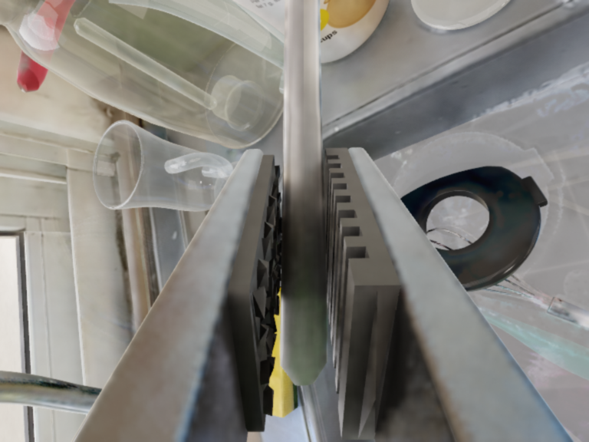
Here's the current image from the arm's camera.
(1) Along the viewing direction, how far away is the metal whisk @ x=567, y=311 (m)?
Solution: 0.268 m.
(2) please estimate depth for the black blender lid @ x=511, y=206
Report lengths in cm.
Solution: 27.5 cm.
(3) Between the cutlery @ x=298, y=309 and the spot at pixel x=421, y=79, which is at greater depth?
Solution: The spot at pixel x=421, y=79.
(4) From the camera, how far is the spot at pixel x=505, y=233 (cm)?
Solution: 26.9 cm.
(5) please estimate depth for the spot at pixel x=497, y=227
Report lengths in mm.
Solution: 274 mm.
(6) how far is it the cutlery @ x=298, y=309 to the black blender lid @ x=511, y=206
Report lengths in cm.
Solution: 27.4 cm.
